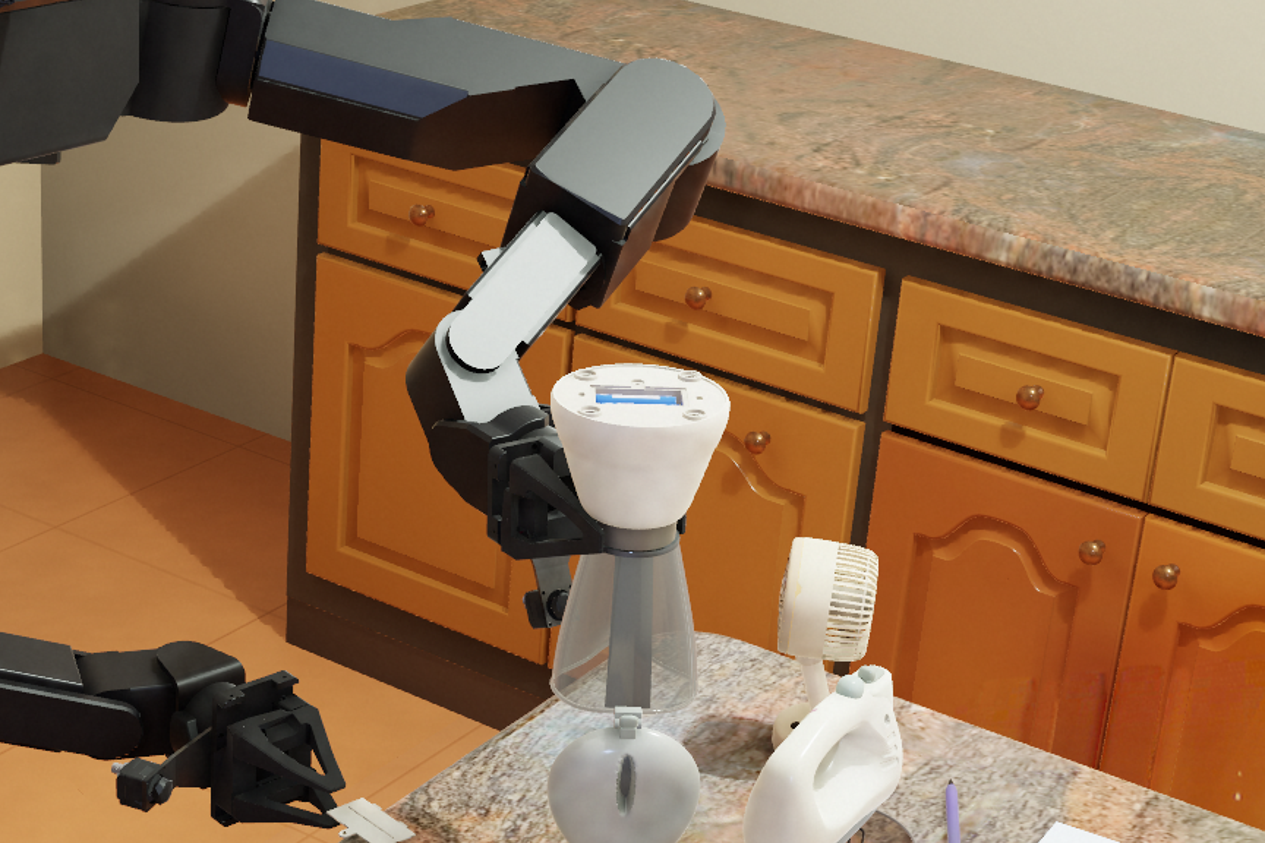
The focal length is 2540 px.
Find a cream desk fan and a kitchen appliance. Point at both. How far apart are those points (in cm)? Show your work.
Cream desk fan: at (825, 590), depth ≈ 176.2 cm
Kitchen appliance: at (612, 461), depth ≈ 150.6 cm
Difference in the image plane ≈ 17.3 cm
Depth difference = 176.2 - 150.6 = 25.6 cm
Distance = √(difference in the image plane² + depth difference²) = √(17.3² + 25.6²) = 30.9 cm
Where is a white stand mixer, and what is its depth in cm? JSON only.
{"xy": [786, 827], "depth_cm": 146.7}
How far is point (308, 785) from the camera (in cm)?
171.5
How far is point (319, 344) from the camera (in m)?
3.524
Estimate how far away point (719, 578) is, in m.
3.259
